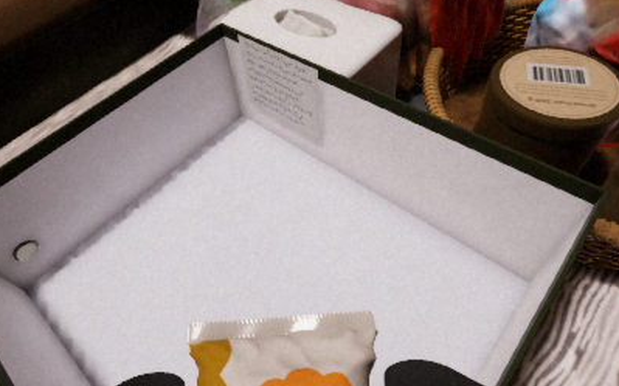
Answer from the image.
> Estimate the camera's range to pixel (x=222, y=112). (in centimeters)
Looks like 44.0 cm.
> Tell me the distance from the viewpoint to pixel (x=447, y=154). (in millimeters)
The camera is 298 mm from pixel (x=447, y=154).
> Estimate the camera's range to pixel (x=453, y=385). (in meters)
Its depth is about 0.134 m.
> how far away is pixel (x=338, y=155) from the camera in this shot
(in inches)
Pixel (x=338, y=155) sits about 15.4 in away.
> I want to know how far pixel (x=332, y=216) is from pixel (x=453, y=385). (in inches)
~9.9 in
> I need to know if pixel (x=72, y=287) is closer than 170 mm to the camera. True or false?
False.
